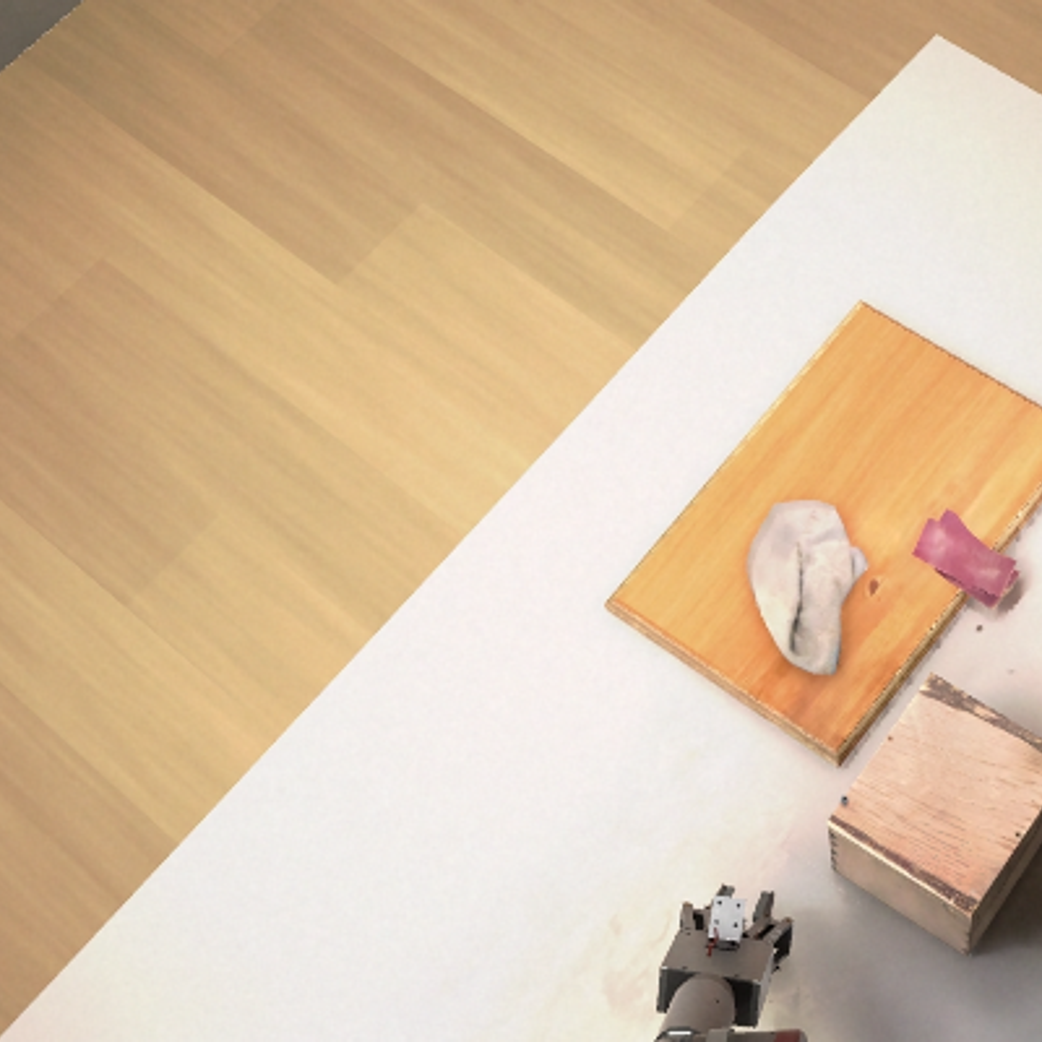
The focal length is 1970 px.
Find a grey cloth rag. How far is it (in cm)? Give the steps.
Pixel: (814, 577)
Edge pixels: (747, 566), (846, 596)
Apparent size = sqrt((846 - 747)**2 + (596 - 566)**2) = 103 px
Actual size ~ 10.2 cm
Depth = focal length * actual size / apparent size = 1970 * 10.2 / 103 = 195.1 cm
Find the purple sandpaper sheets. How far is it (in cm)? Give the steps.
Pixel: (983, 563)
Edge pixels: (925, 527), (1008, 591)
Apparent size = sqrt((1008 - 925)**2 + (591 - 527)**2) = 105 px
Actual size ~ 10.7 cm
Depth = focal length * actual size / apparent size = 1970 * 10.7 / 105 = 200.8 cm
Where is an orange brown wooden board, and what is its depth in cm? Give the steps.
Pixel: (894, 451)
Edge pixels: (720, 687), (969, 362)
Apparent size = sqrt((969 - 720)**2 + (687 - 362)**2) = 409 px
Actual size ~ 43.6 cm
Depth = focal length * actual size / apparent size = 1970 * 43.6 / 409 = 210.0 cm
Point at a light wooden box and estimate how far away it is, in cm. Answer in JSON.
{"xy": [889, 884], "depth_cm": 175.7}
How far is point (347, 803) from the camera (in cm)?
191.8
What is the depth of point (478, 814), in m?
1.901
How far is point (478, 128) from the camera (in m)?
3.112
